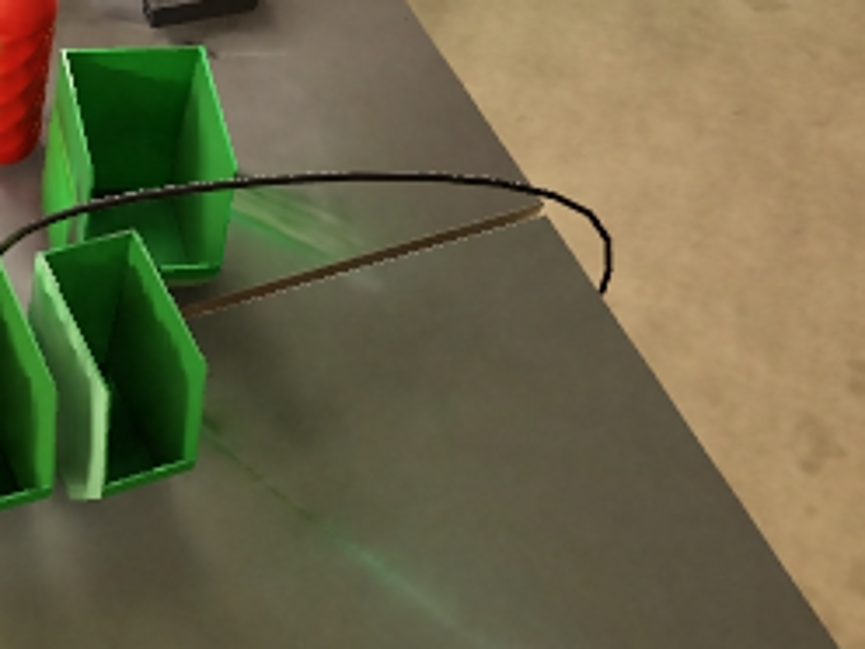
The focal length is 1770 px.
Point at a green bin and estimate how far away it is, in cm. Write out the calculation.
Pixel: (134, 329)
Edges: (96, 238), (143, 484)
Span in pixels = √((143 − 96)² + (484 − 238)²) = 250 px
True span ≈ 21.0 cm
Distance from the camera = focal length × true span / span in pixels = 1770 × 21.0 / 250 = 148.7 cm
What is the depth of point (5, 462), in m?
1.564
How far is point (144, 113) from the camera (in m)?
1.675
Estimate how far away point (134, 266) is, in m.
1.504
